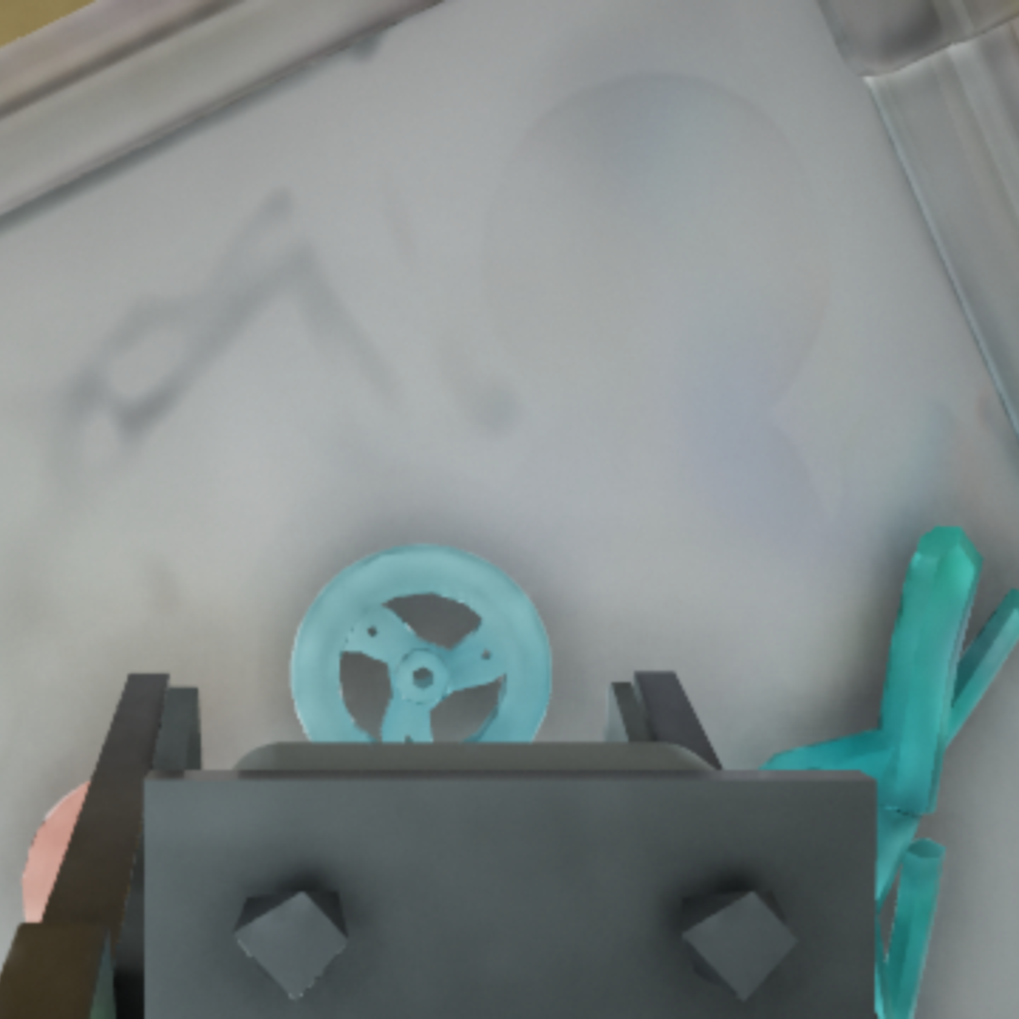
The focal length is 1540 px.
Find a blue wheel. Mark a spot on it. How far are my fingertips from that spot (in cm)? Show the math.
Where the fingertips would meet: pixel (401, 741), depth ≈ 15.8 cm
Blue wheel: pixel (459, 581), depth ≈ 17.8 cm
Ahead = object depth − fingertip depth = 17.8 − 15.8 = 2.0 cm
Right of the fingertips ≈ 0.8 cm
Down from the fingertips ≈ -1.5 cm
Straight-line distance = √(ahead² + right² + down²) = √(2.0² + 0.8² + (-1.5)²) = 2.6 cm
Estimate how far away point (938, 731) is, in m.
0.175
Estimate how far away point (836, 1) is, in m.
0.173
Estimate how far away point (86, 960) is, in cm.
11.0
